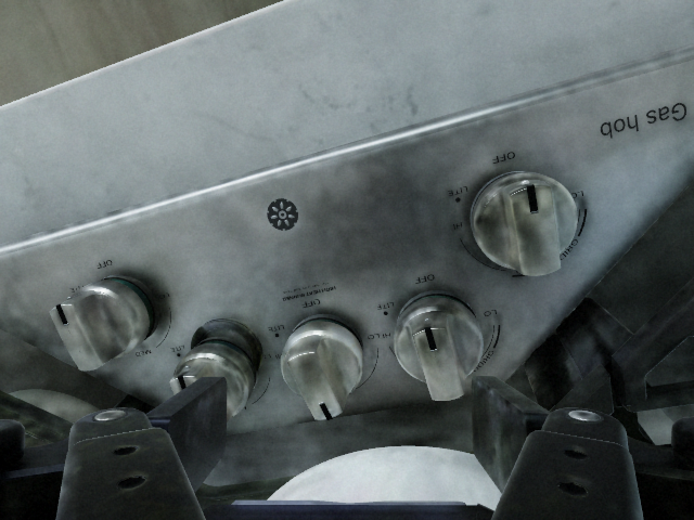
(1) Shift the hand to face pixel (646, 10): how much over and up or down? Round it. Use a full sentence.
Solution: Lining up the fingers on pixel (646, 10) means moving them 13 cm right and 15 cm up.
(2) Shift the hand to face pixel (400, 484): how much over and up or down? Round it. Use a full sentence.
Solution: Lining up the fingers on pixel (400, 484) means moving them 2 cm right and 5 cm down.
(3) Shift the hand to face pixel (415, 481): how much over and up or down? Round it. Use a full sentence.
Solution: Lining up the fingers on pixel (415, 481) means moving them 3 cm right and 5 cm down.
(4) Determine the axial distance between the fingertips and the stove knob at (331, 351). Round it. Use a full sentence.
Solution: The stove knob at (331, 351) lies ahead of the gripper tips, along the gripper axis, by 8 cm.
